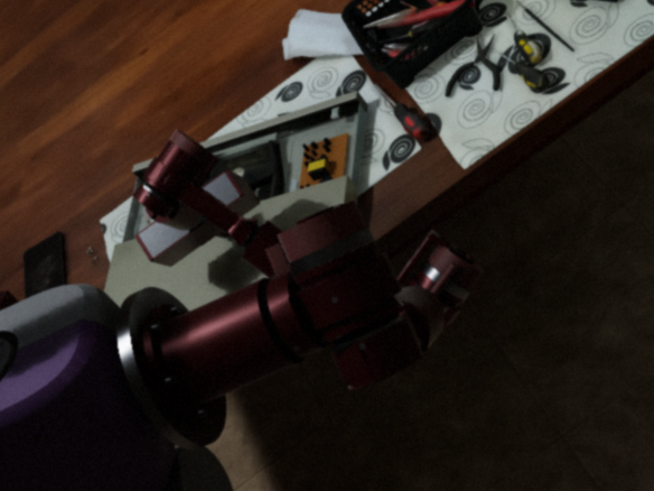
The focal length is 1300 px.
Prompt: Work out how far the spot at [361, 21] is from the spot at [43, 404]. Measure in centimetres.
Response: 104cm.

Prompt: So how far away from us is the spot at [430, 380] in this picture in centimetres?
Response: 270cm.

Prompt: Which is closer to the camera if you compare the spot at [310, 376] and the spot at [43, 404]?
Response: The spot at [43, 404].

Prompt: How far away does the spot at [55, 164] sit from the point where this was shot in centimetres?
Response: 240cm.

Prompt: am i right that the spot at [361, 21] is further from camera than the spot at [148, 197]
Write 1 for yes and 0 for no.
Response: 1

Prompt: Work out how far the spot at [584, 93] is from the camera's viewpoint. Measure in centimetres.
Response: 182cm.

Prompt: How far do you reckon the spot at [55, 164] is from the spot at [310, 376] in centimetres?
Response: 80cm.

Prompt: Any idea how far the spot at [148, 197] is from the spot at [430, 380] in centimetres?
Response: 120cm.

